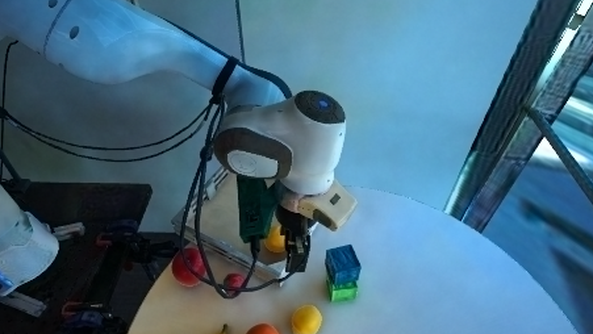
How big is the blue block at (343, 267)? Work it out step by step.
Real size ≈ 7.5 cm
Edges: (337, 247), (348, 282)
Size in pixels = √((348 - 337)² + (282 - 247)²) = 37 px
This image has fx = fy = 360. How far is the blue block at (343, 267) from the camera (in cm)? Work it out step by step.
Distance = focal length · real size / size in pixels = 360 · 7.5 / 37 = 73.0 cm
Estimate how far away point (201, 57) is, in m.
0.52
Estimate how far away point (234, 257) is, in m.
0.82
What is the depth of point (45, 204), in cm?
103.5
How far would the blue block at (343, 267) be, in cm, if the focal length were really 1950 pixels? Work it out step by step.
Distance = focal length · real size / size in pixels = 1950 · 7.5 / 37 = 395.3 cm
